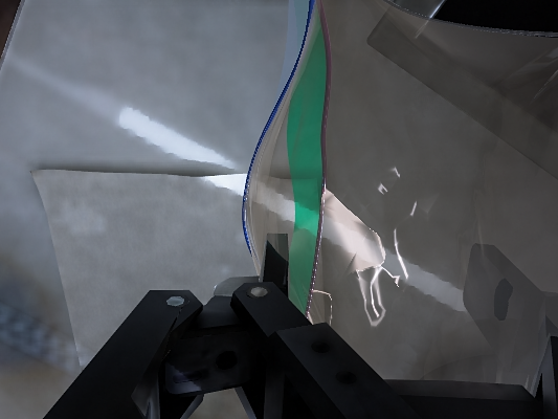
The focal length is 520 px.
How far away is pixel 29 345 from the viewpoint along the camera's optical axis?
369 millimetres

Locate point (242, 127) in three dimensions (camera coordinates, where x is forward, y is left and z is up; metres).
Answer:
(0.271, 0.019, 0.043)

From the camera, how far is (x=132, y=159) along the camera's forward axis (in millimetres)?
290

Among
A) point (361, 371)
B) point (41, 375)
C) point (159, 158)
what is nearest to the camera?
point (361, 371)

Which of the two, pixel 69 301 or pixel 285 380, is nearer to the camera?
pixel 285 380

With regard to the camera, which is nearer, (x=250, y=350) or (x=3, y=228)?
(x=250, y=350)

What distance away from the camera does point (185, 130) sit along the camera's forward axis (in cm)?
27.7

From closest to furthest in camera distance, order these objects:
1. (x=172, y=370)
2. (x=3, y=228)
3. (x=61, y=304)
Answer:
(x=172, y=370)
(x=3, y=228)
(x=61, y=304)

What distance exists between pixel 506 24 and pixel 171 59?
0.376 meters

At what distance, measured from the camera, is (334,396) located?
82 mm

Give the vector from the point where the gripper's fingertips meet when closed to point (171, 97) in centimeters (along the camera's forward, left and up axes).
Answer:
(9.7, 8.7, 7.5)

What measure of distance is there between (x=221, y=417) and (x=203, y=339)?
0.280m

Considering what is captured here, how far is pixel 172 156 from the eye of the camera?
0.285 meters

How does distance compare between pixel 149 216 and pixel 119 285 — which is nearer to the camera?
pixel 149 216

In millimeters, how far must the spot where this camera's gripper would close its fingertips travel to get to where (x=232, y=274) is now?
152

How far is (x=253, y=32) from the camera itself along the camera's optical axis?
9.80 inches

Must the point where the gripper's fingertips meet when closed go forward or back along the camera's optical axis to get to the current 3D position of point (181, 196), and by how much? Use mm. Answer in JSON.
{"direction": "forward", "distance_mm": 118}

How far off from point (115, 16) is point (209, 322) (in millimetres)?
195

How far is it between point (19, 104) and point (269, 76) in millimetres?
141

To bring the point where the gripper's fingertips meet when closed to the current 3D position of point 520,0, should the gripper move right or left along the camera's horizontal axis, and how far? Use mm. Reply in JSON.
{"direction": "right", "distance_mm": 195}

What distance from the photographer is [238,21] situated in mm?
248

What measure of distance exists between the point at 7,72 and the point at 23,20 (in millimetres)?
31

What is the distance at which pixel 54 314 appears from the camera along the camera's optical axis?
35.2 centimetres

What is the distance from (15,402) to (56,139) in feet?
0.760

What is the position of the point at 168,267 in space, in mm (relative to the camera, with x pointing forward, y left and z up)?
(317, 68, -35)

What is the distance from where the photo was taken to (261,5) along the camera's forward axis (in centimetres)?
24.3

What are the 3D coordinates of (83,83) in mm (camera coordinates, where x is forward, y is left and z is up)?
(274, 103, 67)
